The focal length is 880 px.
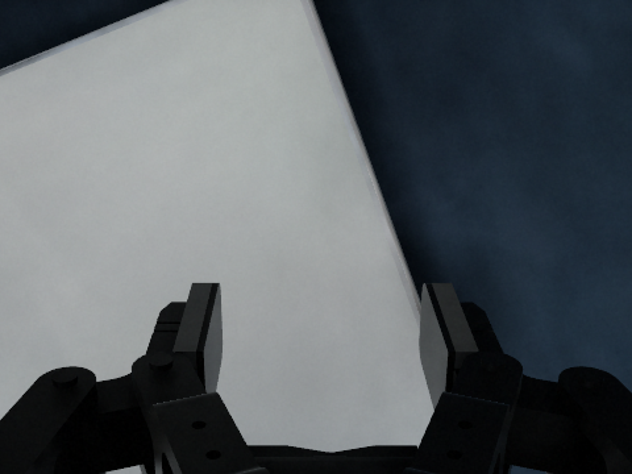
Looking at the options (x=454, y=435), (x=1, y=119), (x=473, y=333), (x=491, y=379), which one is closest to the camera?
(x=454, y=435)

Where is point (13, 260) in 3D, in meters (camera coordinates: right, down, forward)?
(-0.098, 0.007, 0.284)

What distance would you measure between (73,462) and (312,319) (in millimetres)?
108

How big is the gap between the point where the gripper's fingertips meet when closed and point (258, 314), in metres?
0.053

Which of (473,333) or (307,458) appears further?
(473,333)

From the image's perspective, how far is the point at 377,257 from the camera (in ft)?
0.849

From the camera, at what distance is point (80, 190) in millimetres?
271

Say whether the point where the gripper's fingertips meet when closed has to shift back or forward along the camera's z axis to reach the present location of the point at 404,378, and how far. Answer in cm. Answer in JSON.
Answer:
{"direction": "forward", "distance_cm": 4.7}

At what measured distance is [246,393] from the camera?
11.16 inches

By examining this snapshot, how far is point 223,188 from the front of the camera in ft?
0.855

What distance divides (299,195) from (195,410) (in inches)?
4.33

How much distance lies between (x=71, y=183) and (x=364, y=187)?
91 millimetres

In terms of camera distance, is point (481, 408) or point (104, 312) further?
point (104, 312)

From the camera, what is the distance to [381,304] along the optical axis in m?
0.263

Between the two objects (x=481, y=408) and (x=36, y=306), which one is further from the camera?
(x=36, y=306)

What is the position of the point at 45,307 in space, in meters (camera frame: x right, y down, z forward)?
(-0.089, 0.023, 0.288)

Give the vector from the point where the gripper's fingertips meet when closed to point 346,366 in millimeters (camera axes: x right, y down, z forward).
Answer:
(8, 18, 50)

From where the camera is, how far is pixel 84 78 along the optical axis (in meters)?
0.258

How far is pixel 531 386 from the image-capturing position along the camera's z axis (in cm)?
18.4

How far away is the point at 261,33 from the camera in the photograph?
24.3 centimetres

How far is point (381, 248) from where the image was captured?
258 mm

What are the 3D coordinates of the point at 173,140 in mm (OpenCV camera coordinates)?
(-42, -28, 259)

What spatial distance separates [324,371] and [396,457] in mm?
120

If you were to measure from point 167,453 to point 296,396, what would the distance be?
132 mm

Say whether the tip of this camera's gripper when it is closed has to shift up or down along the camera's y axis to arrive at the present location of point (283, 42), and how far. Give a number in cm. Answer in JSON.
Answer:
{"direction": "up", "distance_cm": 7.5}

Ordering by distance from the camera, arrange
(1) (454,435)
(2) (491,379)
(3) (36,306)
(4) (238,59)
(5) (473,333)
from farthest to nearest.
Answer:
1. (3) (36,306)
2. (4) (238,59)
3. (5) (473,333)
4. (2) (491,379)
5. (1) (454,435)

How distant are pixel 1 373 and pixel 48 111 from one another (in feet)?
0.316
